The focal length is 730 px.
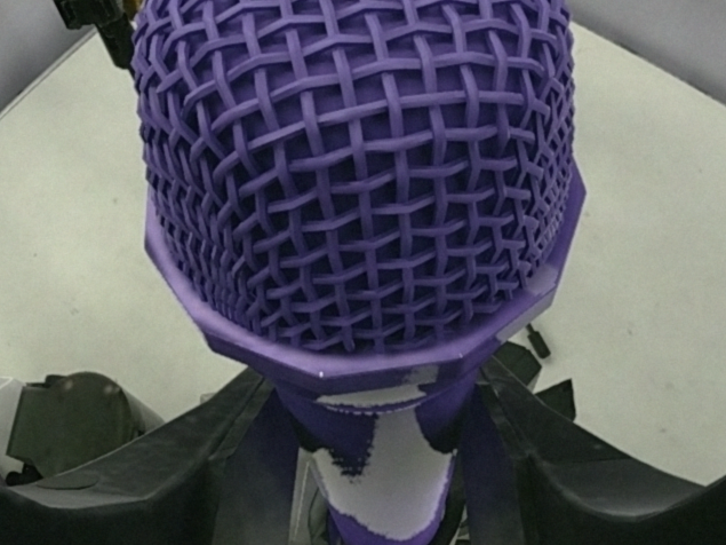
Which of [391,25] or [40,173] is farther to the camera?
[40,173]

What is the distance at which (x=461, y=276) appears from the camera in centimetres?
6.6

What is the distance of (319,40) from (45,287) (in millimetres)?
681

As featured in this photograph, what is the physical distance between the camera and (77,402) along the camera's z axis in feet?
1.062

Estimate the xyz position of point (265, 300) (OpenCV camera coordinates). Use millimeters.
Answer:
(-9, 2, 65)

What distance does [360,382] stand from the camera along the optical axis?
70 millimetres

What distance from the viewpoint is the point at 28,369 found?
0.623 m

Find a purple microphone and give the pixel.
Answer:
(382, 41)

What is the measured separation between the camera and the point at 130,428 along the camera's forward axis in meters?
0.314

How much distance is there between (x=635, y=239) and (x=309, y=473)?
424mm

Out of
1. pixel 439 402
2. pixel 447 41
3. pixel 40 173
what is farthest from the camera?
pixel 40 173

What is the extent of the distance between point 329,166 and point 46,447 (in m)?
0.314

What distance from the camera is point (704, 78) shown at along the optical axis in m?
0.669

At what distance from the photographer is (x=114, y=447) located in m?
0.311

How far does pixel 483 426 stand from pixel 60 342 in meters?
0.601

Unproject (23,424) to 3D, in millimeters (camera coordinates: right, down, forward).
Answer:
(-164, 72, 321)

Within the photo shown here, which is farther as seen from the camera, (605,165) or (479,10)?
(605,165)

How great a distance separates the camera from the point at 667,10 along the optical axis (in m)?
0.640
